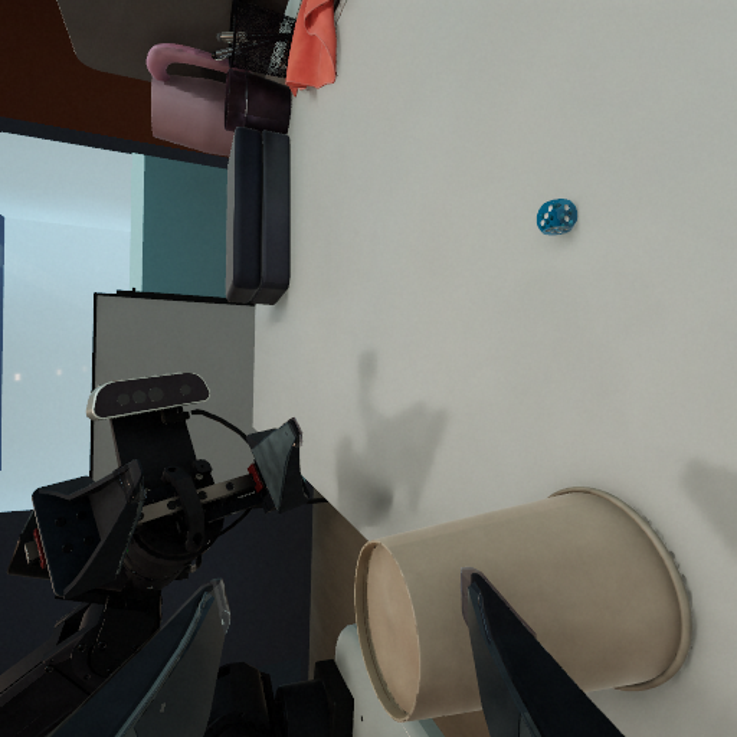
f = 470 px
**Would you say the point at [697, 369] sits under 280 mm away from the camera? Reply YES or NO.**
YES

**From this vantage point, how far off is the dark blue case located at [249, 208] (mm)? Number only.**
726

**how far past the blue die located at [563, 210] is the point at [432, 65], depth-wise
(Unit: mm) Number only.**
126

